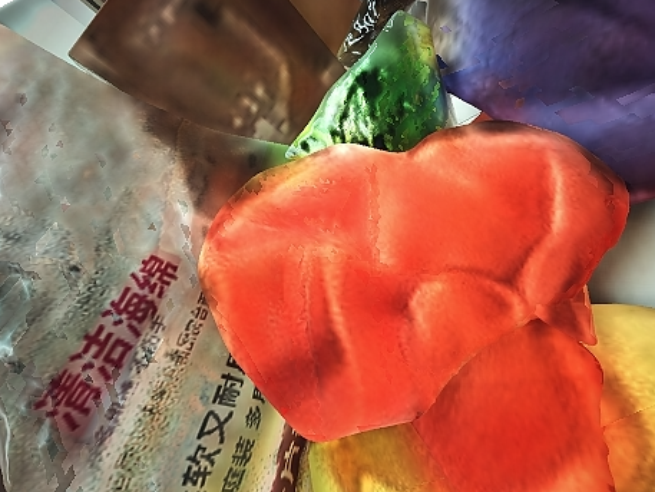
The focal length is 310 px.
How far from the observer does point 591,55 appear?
0.141m

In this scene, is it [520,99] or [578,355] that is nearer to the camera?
[578,355]

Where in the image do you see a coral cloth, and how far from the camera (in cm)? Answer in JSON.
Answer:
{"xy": [486, 238], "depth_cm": 14.8}

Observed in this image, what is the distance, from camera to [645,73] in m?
0.130

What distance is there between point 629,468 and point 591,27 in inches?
7.15

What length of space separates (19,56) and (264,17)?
160mm

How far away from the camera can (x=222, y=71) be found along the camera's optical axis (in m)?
0.242

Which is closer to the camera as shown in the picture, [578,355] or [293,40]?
[578,355]

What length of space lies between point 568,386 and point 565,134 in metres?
0.118

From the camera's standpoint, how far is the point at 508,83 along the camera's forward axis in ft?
0.548

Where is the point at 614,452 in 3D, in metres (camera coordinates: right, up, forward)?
(0.102, -0.074, 0.111)

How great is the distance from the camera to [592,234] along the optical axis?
0.431 ft

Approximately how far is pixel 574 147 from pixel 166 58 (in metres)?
0.261

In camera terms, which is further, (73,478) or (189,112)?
(189,112)

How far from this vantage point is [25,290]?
0.480 ft

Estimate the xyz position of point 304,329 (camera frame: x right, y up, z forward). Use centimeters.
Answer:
(-1.0, -3.6, 13.6)

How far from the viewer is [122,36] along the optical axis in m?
0.208

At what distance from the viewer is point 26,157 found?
6.33 inches
